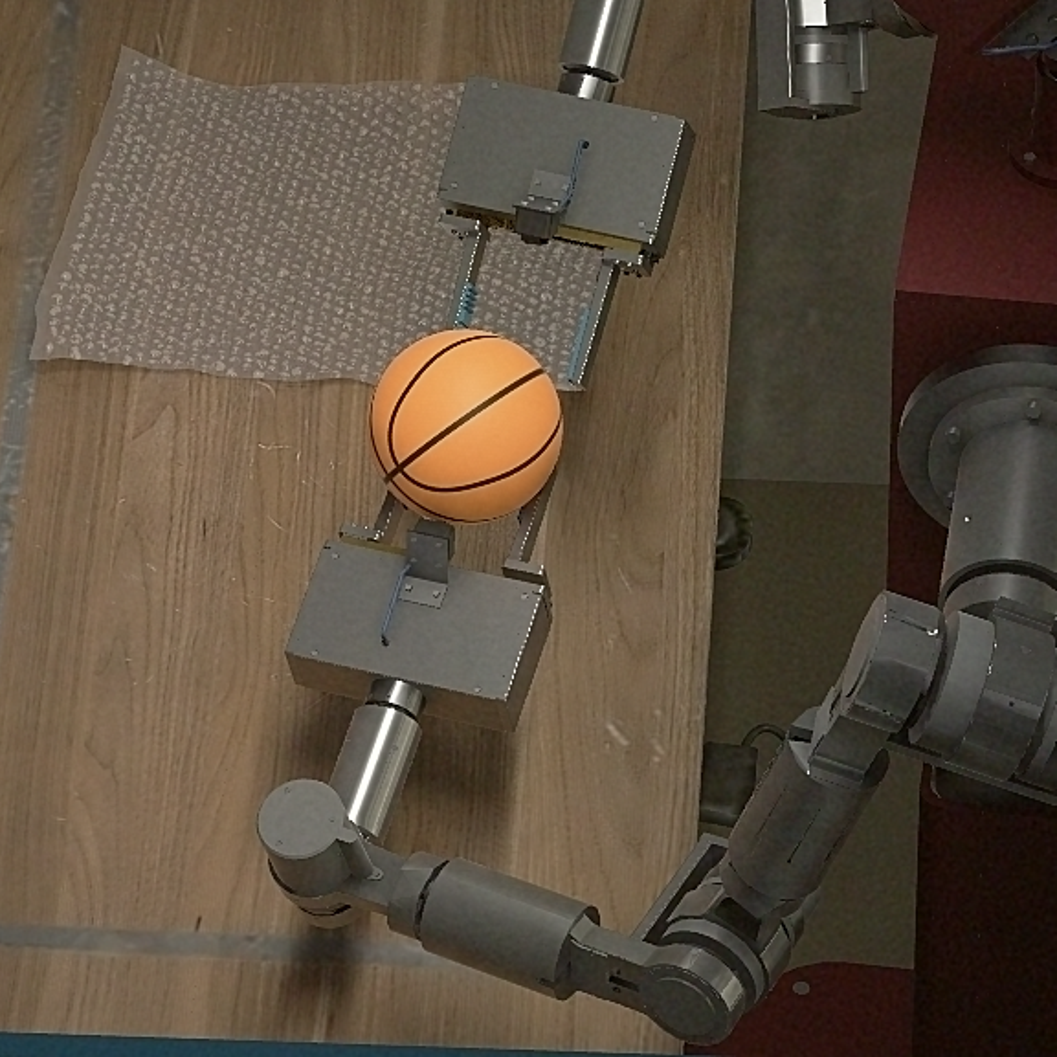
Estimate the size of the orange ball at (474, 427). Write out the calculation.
Actual size ≈ 12.0 cm
Endpoints: (367, 427), (563, 427)
Size in pixels = 563 - 367 = 196 px
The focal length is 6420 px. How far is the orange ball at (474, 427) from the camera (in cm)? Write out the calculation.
Depth = focal length * actual size / size in pixels = 6420 * 12.0 / 196 = 393.1 cm
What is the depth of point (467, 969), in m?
3.983
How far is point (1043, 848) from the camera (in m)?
4.071
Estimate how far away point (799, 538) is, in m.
5.428
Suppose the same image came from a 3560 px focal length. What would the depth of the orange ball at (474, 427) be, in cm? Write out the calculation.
Depth = focal length * actual size / size in pixels = 3560 * 12.0 / 196 = 218.0 cm
